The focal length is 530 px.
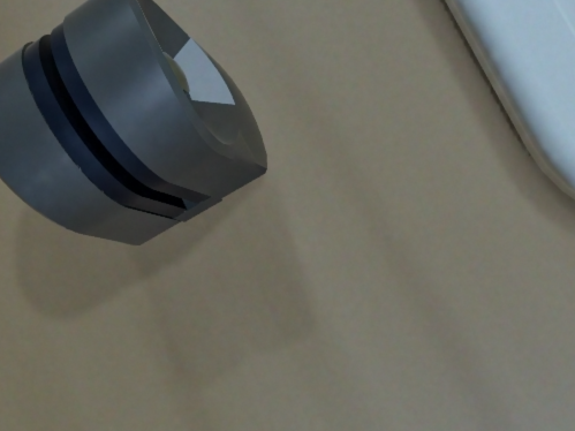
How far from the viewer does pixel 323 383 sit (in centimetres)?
11.9

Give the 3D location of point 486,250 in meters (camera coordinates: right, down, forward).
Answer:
(0.042, 0.008, 0.116)

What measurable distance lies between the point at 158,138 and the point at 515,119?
7.4 centimetres

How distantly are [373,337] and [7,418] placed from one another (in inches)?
3.91

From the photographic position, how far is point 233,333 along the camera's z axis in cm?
12.4

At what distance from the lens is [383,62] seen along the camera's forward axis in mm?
125

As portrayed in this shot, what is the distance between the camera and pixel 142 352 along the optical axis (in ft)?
0.421

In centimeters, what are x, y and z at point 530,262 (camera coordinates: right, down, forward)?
(5.0, 1.0, 11.4)

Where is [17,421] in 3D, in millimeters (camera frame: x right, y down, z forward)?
(-72, 55, 134)

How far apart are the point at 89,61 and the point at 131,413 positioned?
0.085 m

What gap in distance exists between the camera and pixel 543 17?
0.357ft

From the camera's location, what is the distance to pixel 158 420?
0.125 m

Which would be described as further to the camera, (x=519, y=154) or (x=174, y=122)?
(x=519, y=154)

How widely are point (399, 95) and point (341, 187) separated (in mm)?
24

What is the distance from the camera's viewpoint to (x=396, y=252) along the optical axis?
0.119 metres

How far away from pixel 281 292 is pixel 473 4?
71 mm

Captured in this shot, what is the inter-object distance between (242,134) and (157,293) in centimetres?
4.6

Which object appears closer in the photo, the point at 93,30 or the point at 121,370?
the point at 93,30

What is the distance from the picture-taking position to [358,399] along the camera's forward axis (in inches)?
4.59

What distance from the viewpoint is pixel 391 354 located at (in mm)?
117

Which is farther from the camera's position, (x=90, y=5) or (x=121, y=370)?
(x=121, y=370)
